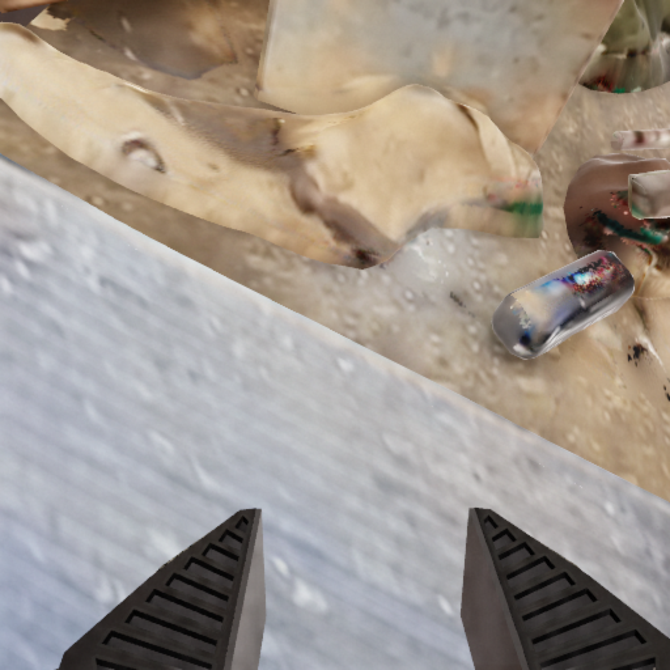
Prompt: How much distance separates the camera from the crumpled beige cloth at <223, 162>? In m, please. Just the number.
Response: 0.411

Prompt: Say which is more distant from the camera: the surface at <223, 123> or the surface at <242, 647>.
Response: surface at <223, 123>

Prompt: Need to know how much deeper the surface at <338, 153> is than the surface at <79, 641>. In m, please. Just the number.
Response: 0.323

